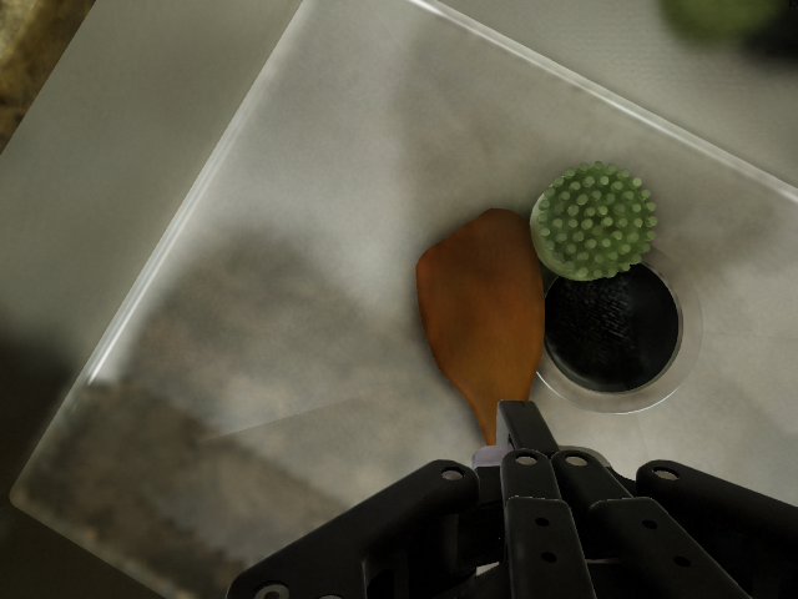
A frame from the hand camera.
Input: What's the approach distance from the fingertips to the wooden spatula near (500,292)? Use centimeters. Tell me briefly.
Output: 14.4 centimeters more.
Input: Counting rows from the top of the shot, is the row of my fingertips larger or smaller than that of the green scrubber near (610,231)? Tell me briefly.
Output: The row number is larger for the fingertips.
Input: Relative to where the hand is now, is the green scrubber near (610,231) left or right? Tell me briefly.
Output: Right!
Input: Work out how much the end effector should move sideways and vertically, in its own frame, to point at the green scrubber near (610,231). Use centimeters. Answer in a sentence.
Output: You'd move 7.4 centimeters right and 5.5 centimeters up.
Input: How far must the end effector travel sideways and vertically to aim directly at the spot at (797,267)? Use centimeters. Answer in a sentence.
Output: You'd go 19.6 centimeters right and 3.2 centimeters up.
